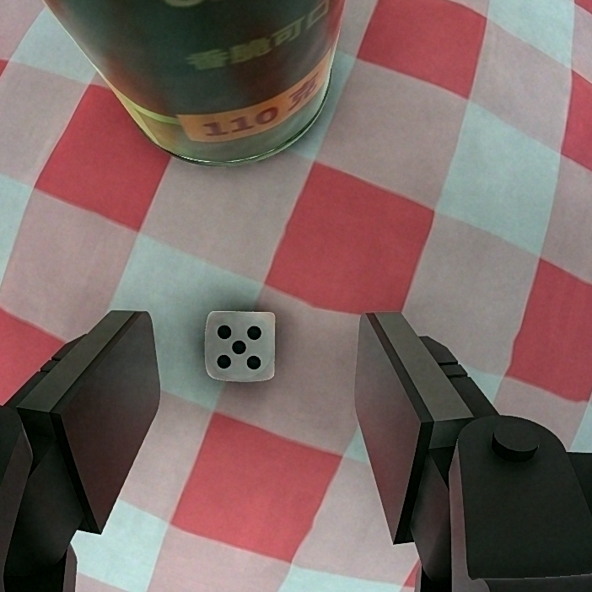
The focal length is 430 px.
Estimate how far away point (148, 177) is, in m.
0.13
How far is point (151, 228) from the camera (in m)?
0.12
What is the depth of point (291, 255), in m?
0.12
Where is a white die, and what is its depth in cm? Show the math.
Position in the image: (233, 341)
Edges: (204, 346), (274, 346)
Span in pixels = 274 - 204 = 70 px
Physical span ≈ 1.7 cm
Depth = focal length * physical span / span in pixels = 430 * 1.7 / 70 = 10.4 cm
